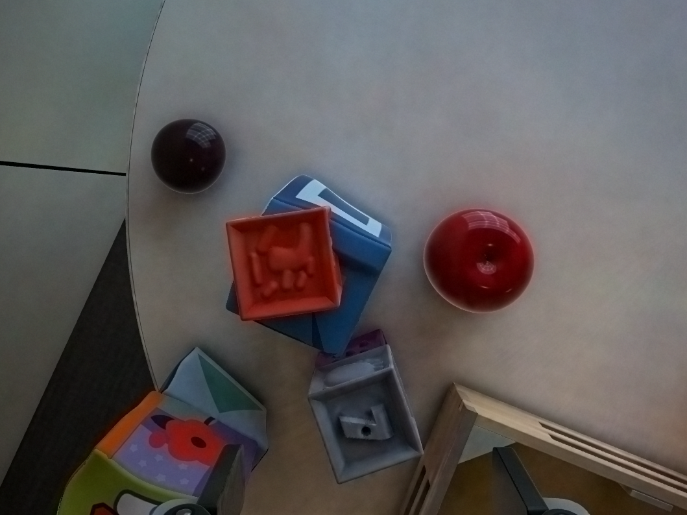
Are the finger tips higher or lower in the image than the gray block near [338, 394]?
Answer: Lower
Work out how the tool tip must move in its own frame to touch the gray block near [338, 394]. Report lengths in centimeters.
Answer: left: 1.3; down: 2.6; forward: 11.4
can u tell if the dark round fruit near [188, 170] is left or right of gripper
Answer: left
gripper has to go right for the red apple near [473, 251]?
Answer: Yep
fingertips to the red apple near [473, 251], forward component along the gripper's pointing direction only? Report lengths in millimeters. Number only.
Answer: 153
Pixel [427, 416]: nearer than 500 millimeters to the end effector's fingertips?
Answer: Yep
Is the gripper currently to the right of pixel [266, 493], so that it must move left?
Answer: Yep
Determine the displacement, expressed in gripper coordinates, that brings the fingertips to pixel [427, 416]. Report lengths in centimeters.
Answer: right: 5.3; down: 8.8; forward: 21.8
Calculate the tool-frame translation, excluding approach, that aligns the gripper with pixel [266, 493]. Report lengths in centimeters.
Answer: left: 7.3; down: 14.9
